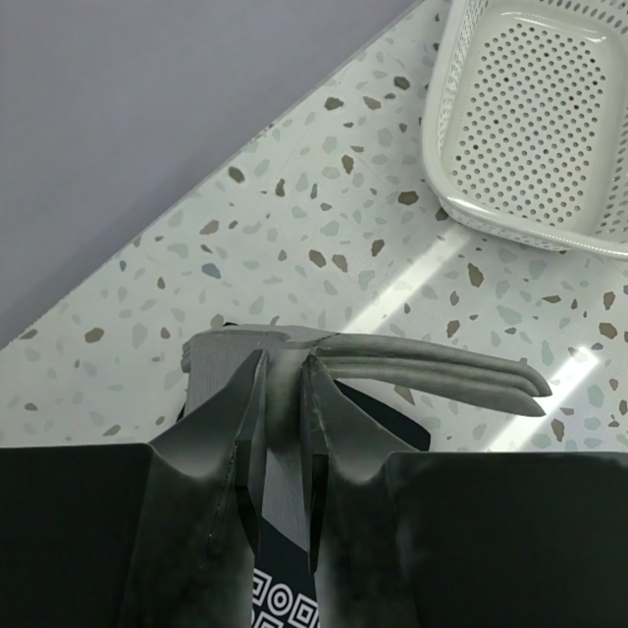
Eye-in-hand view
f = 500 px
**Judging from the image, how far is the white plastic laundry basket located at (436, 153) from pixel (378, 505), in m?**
Roughly 0.401 m.

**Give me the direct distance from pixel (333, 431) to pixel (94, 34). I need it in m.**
Roughly 0.310 m.

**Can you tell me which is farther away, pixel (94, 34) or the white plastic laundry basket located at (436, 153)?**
The white plastic laundry basket located at (436, 153).

